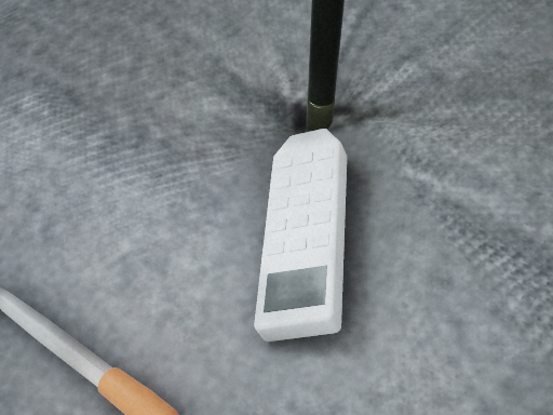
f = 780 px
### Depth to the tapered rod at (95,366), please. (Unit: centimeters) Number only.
40.3

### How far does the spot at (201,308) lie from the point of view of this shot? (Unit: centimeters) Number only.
42.8

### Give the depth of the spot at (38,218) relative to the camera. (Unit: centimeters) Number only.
47.6

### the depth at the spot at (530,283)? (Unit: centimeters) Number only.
39.9

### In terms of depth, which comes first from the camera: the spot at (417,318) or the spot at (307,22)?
spot at (417,318)

